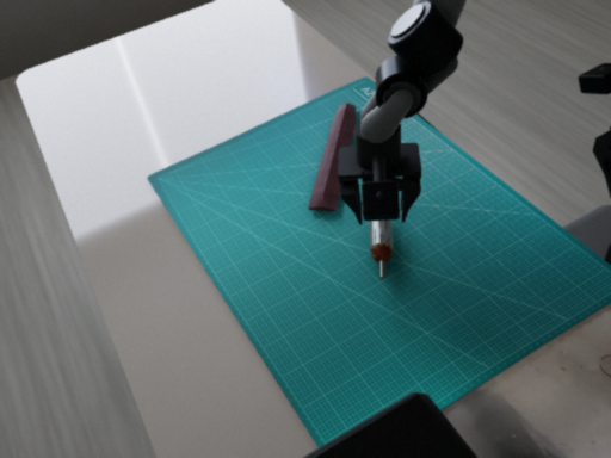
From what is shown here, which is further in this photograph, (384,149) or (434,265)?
(434,265)

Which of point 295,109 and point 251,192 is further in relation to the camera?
point 295,109

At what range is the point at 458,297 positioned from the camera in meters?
0.818

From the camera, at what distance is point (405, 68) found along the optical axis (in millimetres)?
702

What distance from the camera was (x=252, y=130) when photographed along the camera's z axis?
111.4 cm

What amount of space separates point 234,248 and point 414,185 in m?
0.292

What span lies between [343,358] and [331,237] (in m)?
0.202

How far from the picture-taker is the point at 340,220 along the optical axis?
939mm

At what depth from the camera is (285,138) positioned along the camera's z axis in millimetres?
1086

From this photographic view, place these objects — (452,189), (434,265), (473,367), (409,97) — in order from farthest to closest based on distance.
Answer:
(452,189) > (434,265) > (473,367) > (409,97)

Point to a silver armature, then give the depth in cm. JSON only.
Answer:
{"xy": [384, 231], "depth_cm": 87.1}

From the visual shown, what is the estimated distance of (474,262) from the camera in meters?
0.853

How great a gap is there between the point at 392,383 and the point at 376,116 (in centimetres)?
31.3

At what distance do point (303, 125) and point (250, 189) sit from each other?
0.568 feet

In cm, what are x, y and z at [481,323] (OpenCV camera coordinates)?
(21.9, 11.8, 78.7)

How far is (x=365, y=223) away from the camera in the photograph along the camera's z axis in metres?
0.927

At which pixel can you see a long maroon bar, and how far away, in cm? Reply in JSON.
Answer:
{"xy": [325, 185], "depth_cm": 96.7}

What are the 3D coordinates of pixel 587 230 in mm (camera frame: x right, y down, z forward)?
(702, 4, 1572)

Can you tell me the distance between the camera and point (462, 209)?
0.923m
